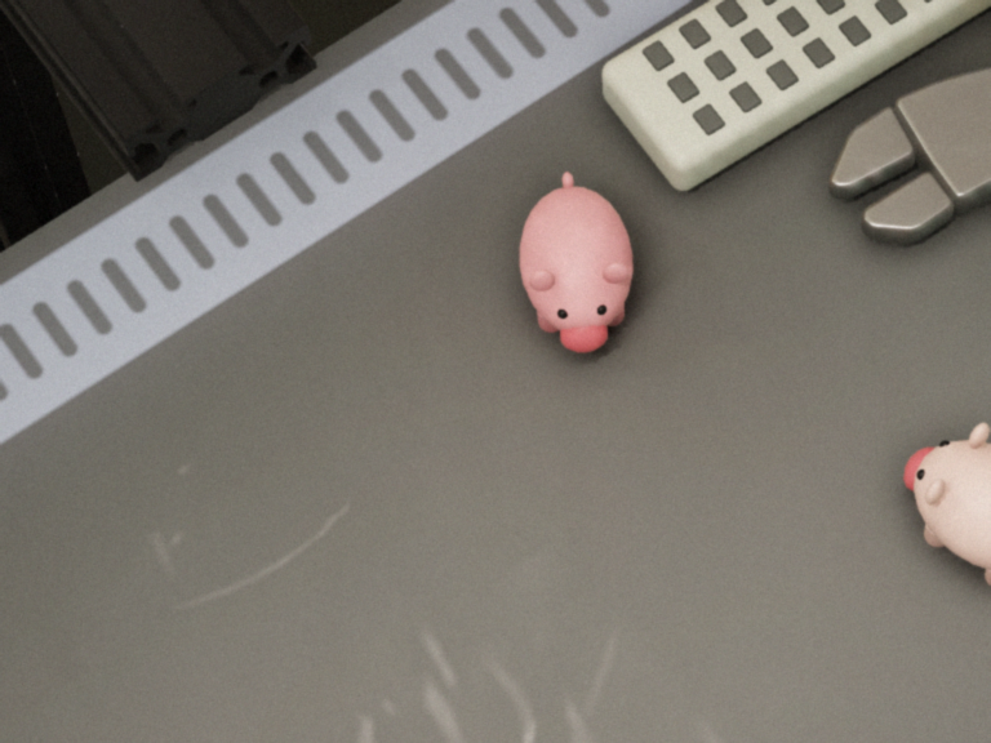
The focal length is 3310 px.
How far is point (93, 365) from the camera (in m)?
0.89
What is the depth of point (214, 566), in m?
0.86
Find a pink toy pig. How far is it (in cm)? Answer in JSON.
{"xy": [558, 241], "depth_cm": 86.2}
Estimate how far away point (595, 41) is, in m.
0.92
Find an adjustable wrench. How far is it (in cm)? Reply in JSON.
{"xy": [924, 125], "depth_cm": 89.0}
